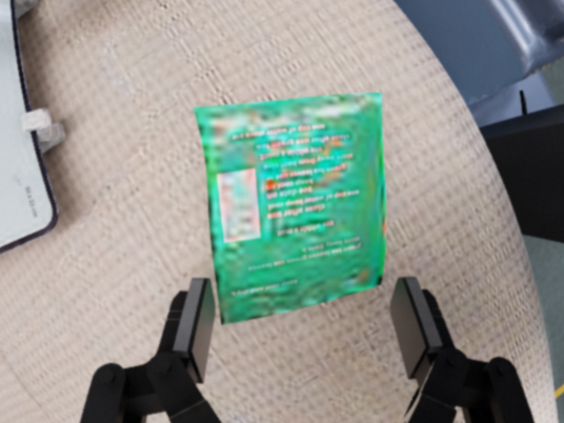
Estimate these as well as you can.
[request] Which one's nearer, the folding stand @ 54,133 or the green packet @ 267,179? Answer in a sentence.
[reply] From the camera's viewpoint, the closer of the folding stand @ 54,133 and the green packet @ 267,179 is the green packet.
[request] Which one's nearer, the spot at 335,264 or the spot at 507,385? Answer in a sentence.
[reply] From the camera's viewpoint, the closer of the spot at 335,264 and the spot at 507,385 is the spot at 507,385.
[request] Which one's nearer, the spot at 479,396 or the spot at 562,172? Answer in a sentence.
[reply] From the camera's viewpoint, the closer of the spot at 479,396 and the spot at 562,172 is the spot at 479,396.
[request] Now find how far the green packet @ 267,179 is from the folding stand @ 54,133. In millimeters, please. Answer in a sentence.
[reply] distance from the folding stand @ 54,133 to the green packet @ 267,179 is roughly 176 millimeters
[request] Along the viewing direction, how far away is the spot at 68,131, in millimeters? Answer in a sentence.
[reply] The camera is separated from the spot at 68,131 by 221 millimeters.
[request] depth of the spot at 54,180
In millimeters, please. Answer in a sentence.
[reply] The depth of the spot at 54,180 is 222 millimeters.
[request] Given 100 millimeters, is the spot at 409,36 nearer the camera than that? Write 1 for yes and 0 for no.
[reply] 0
